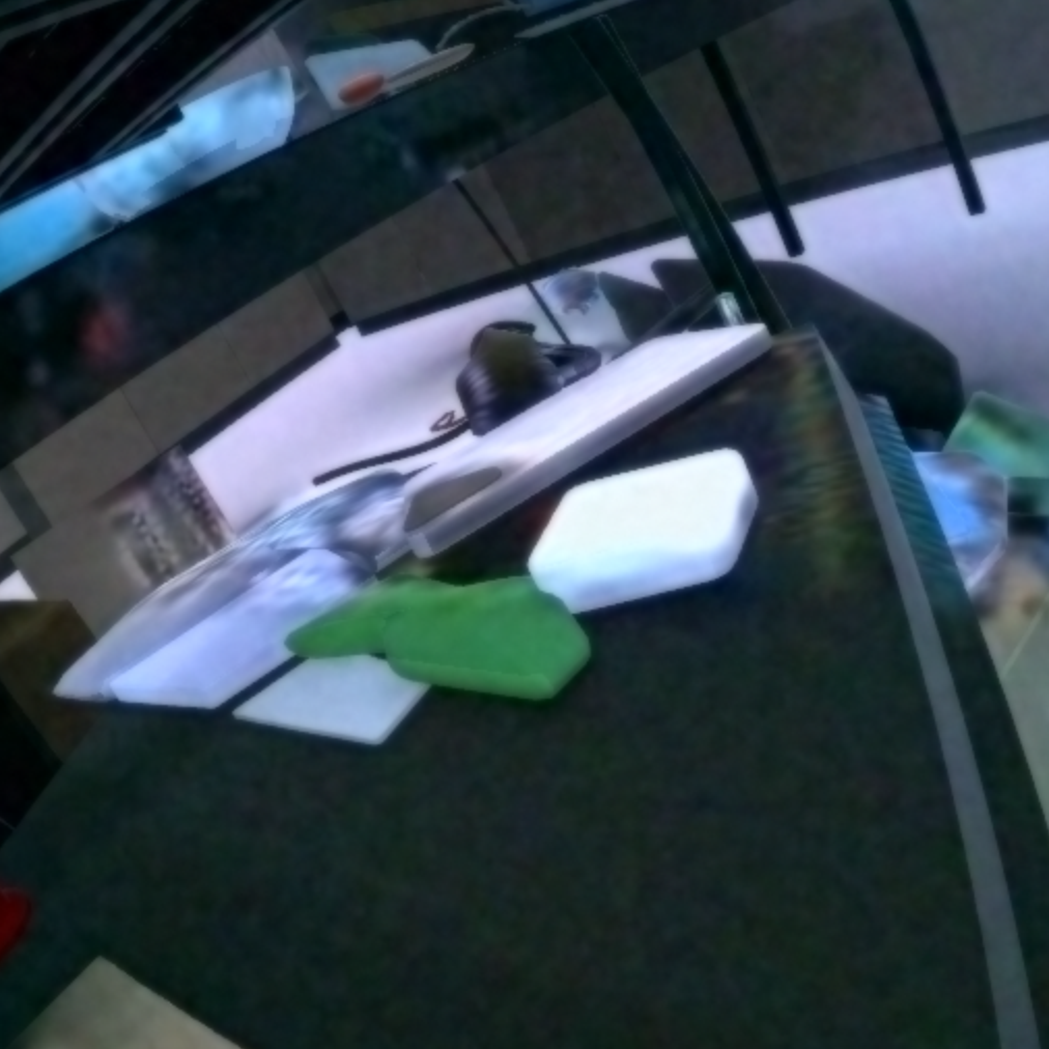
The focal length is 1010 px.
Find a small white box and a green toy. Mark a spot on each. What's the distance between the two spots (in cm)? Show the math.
Small white box: pixel (622, 537), depth ≈ 21.9 cm
Green toy: pixel (523, 649), depth ≈ 20.7 cm
Difference in the image plane ≈ 3.2 cm
Depth difference = 21.9 - 20.7 = 1.2 cm
Distance = √(difference in the image plane² + depth difference²) = √(3.2² + 1.2²) = 3.4 cm
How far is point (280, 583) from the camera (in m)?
0.33
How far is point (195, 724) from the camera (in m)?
0.28
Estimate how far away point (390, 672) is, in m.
0.25
